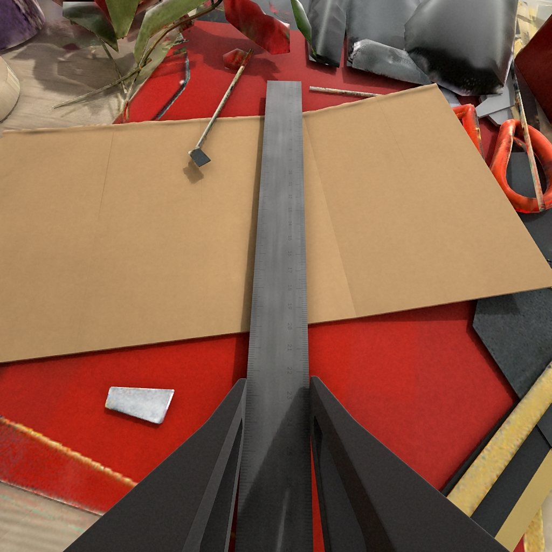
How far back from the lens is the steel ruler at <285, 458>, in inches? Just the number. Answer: 4
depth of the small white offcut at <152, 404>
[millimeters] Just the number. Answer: 115
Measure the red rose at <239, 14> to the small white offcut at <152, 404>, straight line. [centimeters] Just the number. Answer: 29
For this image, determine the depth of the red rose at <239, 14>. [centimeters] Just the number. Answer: 21
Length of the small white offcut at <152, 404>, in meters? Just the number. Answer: 0.03
